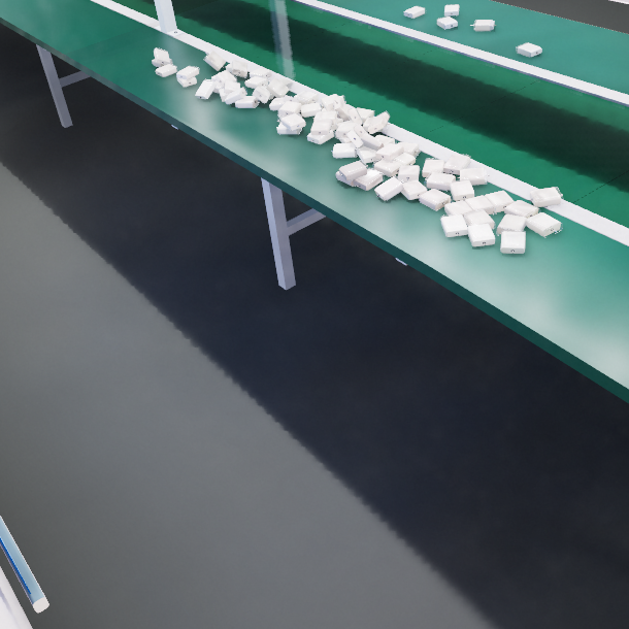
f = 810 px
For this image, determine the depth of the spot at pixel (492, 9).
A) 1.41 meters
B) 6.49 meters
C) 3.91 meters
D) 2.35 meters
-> D)
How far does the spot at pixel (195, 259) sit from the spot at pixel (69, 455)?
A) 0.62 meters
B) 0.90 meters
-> B)
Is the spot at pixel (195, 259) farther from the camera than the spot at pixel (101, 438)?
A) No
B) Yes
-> B)
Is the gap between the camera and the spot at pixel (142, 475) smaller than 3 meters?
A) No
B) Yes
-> B)
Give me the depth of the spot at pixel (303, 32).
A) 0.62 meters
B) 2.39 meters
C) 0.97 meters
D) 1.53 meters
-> B)
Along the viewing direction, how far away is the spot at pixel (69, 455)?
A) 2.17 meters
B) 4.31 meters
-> A)
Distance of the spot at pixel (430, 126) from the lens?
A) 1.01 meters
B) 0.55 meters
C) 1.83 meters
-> C)
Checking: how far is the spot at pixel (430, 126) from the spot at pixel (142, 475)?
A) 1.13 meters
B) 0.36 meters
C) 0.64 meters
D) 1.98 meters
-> A)
